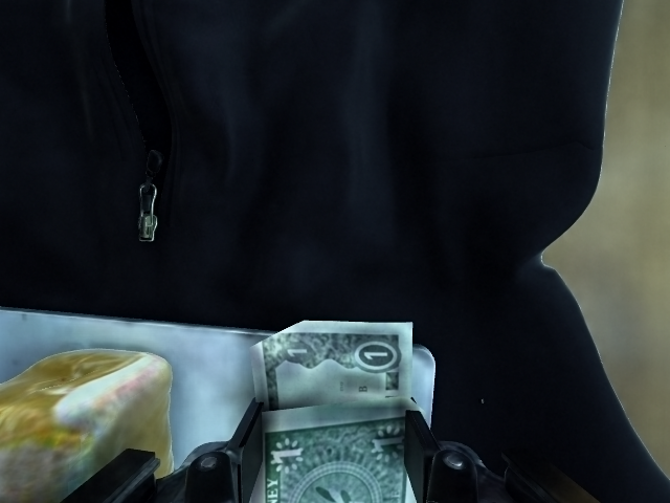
> Is the separation between the surface at (262, 17) and the camera under 10 centimetres? (yes/no)
No
> What's the distance from my viewpoint to the surface at (89, 200)?
15.8 centimetres
> Between the surface at (179, 55) and the surface at (576, 178), what's closest to the camera?
The surface at (576, 178)
> Can you tell how far the surface at (259, 231) is from the camera?
14.7 centimetres
> Distance of the surface at (68, 50) from the lens?
14.6 centimetres
